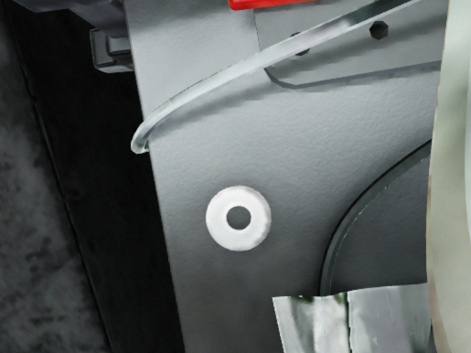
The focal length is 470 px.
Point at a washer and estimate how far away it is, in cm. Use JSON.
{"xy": [258, 228], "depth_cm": 16.2}
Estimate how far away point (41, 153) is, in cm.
18.6
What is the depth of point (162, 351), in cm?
24.3
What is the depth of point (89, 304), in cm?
18.8
